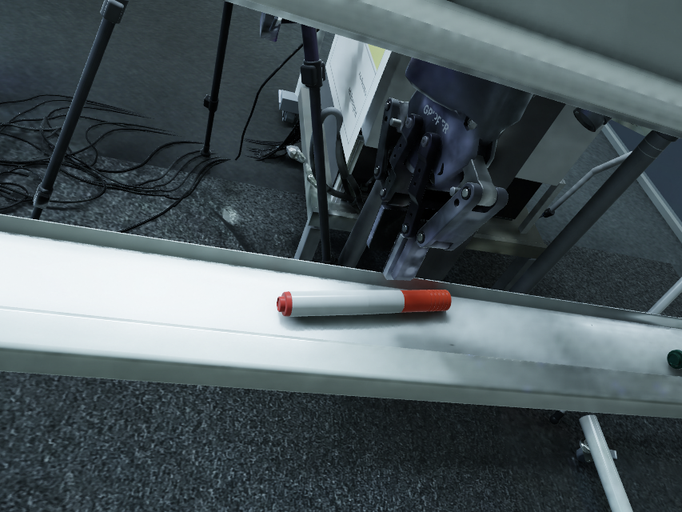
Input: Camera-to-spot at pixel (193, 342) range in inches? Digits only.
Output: 11.3
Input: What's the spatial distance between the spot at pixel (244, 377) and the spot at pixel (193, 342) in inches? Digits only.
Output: 1.4
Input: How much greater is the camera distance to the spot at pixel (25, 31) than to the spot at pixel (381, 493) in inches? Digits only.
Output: 25.2
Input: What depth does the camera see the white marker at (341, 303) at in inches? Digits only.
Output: 13.9
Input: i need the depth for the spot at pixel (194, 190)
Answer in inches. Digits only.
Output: 53.5
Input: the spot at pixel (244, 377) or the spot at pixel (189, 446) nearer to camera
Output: spot at pixel (244, 377)
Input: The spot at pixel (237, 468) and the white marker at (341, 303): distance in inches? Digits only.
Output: 27.2
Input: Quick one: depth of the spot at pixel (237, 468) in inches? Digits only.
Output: 36.2
